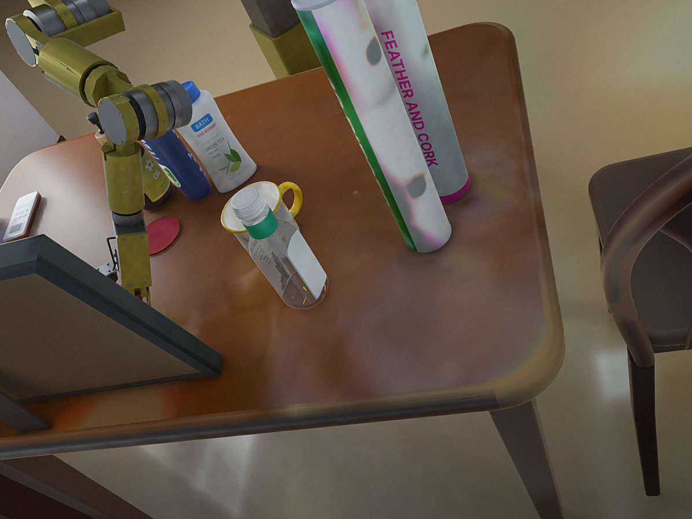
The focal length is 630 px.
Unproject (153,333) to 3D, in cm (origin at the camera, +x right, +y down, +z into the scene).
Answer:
(-23.4, 8.9, 76.6)

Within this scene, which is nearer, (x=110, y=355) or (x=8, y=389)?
(x=110, y=355)

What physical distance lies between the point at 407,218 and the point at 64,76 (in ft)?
1.654

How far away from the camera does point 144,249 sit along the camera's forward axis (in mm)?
865

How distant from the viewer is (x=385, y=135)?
742 millimetres

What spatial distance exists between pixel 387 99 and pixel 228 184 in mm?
507

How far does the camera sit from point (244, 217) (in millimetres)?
782

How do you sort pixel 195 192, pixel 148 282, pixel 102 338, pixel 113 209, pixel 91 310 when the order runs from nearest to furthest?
pixel 91 310 → pixel 102 338 → pixel 113 209 → pixel 148 282 → pixel 195 192

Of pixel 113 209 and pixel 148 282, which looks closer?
pixel 113 209

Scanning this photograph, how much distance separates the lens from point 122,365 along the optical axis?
86.2 centimetres

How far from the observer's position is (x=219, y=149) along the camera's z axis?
3.594 ft

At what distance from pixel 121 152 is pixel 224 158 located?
12.64 inches

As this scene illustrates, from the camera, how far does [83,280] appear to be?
666 millimetres

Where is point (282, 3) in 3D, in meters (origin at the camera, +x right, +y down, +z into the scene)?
(-0.135, -0.546, 1.343)

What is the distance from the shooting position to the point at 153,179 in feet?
3.834

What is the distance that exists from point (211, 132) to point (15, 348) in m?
0.467

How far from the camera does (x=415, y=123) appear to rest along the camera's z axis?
2.757 ft
